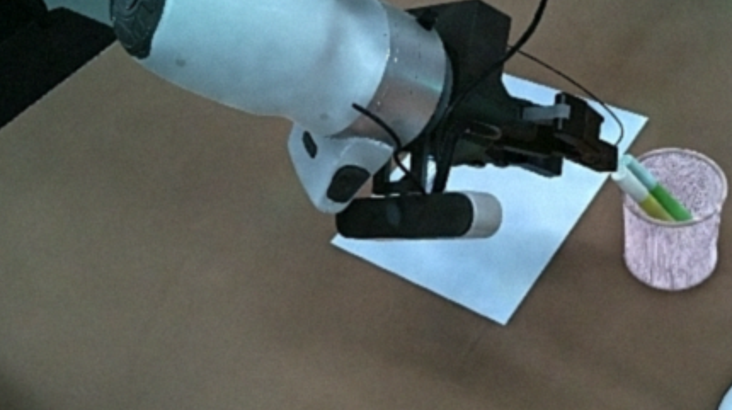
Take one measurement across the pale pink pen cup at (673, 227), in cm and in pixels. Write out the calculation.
Real span ≈ 12.9 cm
Edge pixels: (673, 148), (673, 290)
Span in the image = 290 − 148 = 142 px
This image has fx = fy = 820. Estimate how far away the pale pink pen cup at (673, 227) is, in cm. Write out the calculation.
Depth = focal length × real span ÷ span in the image = 820 × 12.9 ÷ 142 = 74.5 cm
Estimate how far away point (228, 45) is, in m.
0.39
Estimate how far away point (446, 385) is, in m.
0.72
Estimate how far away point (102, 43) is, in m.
1.60
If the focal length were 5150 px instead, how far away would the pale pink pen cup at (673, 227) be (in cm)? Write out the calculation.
Depth = focal length × real span ÷ span in the image = 5150 × 12.9 ÷ 142 = 467.9 cm
